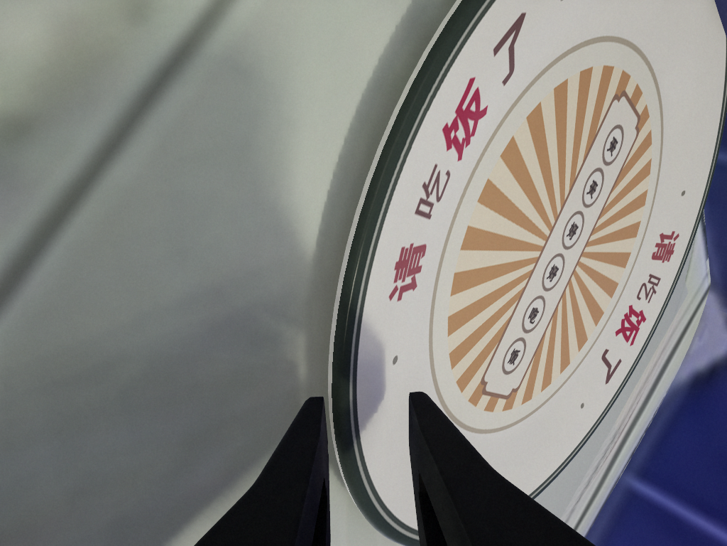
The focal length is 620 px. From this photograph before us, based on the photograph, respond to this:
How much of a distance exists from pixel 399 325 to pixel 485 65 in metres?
0.053

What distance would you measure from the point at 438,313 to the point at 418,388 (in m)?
0.019

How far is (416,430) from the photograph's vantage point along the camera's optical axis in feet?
0.342

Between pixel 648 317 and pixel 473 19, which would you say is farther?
pixel 648 317

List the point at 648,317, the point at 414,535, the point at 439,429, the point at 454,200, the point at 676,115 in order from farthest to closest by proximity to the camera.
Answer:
1. the point at 648,317
2. the point at 676,115
3. the point at 414,535
4. the point at 454,200
5. the point at 439,429

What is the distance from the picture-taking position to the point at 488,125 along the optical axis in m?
0.129

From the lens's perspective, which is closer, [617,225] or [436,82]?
[436,82]

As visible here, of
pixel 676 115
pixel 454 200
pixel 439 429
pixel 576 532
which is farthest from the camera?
pixel 676 115

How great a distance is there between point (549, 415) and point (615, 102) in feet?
0.337

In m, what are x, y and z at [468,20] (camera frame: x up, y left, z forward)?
(0.043, -0.018, 0.105)

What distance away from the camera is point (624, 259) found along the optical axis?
0.687 feet

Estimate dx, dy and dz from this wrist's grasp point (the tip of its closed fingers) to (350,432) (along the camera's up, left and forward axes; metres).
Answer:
(-0.003, 0.003, 0.003)

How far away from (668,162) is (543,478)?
114 millimetres

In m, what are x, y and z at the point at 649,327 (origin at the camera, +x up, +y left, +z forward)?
(-0.021, -0.109, 0.234)

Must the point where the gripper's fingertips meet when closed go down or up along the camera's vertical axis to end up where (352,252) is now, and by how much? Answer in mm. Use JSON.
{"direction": "up", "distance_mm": 32}

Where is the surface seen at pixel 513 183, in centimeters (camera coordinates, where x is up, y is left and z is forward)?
(2.1, -3.5, 14.5)

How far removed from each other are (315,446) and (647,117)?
0.484ft

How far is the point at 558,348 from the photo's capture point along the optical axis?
0.644 feet

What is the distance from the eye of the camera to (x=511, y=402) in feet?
0.609

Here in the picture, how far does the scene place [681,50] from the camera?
177mm

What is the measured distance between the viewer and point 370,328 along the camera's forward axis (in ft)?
0.383

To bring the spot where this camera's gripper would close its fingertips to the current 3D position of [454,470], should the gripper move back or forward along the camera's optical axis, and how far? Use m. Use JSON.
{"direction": "back", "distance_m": 0.036}

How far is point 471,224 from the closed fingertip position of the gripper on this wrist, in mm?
50

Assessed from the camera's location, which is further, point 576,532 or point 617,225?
point 617,225

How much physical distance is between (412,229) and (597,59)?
0.242ft

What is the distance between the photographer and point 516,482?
0.198 m

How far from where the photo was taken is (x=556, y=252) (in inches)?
6.79
